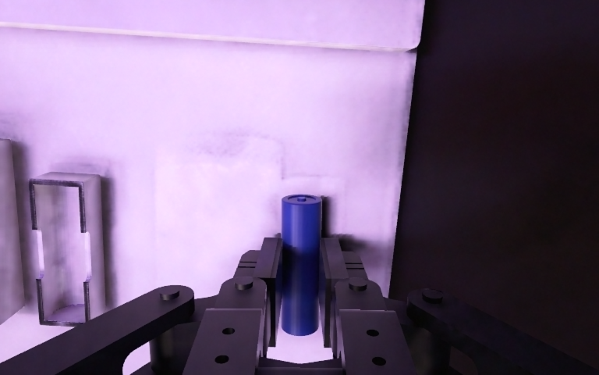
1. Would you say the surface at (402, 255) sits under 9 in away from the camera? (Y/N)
Y
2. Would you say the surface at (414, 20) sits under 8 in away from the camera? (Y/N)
Y
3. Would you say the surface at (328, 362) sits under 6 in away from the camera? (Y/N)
Y
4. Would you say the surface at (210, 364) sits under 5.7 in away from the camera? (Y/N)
Y
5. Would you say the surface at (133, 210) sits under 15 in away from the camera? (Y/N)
Y
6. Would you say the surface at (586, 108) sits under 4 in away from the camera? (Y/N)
N
